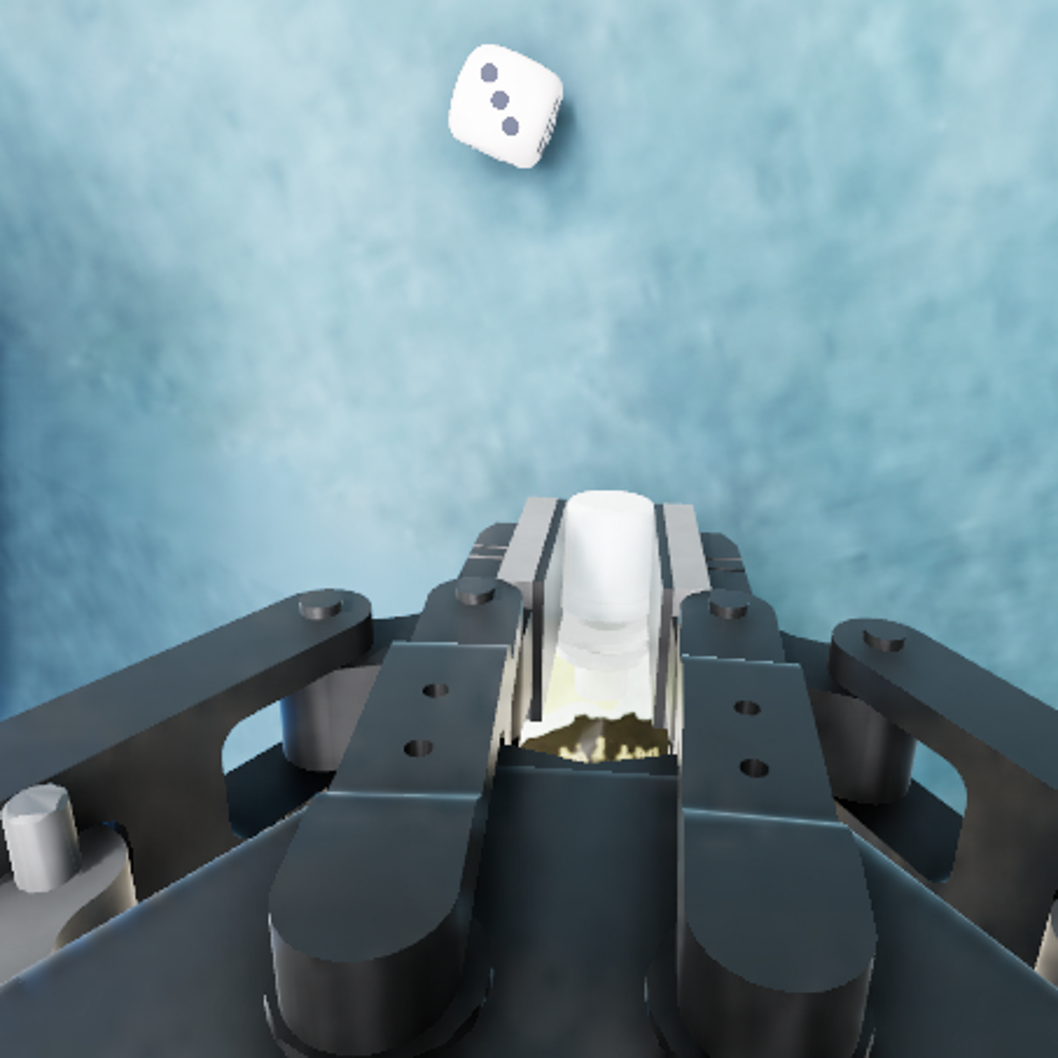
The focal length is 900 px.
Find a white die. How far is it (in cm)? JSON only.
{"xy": [517, 101], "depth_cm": 16.6}
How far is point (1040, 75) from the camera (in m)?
0.18
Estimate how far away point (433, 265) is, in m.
0.19
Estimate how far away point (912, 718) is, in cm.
9.6
